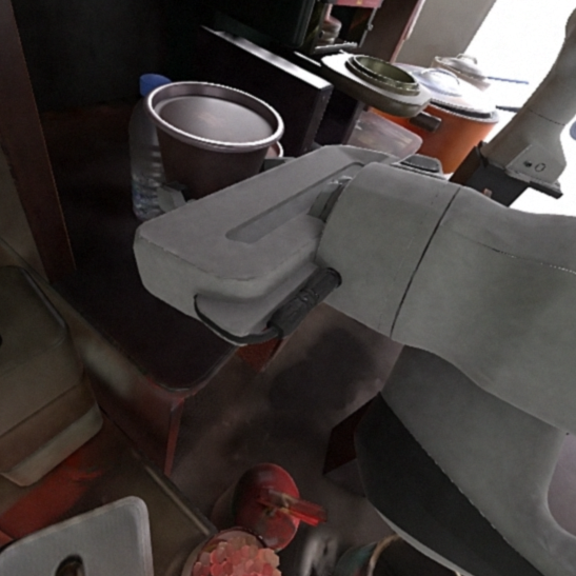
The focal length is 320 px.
farther from camera: pixel (543, 495) than pixel (163, 311)? True or false?
Answer: False.
farther from camera: pixel (285, 459) than pixel (470, 177)? True or false?
Answer: True.
farther from camera: the tissue box near (15, 444) than pixel (183, 85)? True or false?
Answer: True.
farther from camera: pixel (225, 164) than pixel (92, 209)? True or false?
Answer: False.
Estimate the distance that separates pixel (92, 209) and the tissue box near (15, 444). (in cm) No need to be exact.
Answer: Best guess: 27 cm.
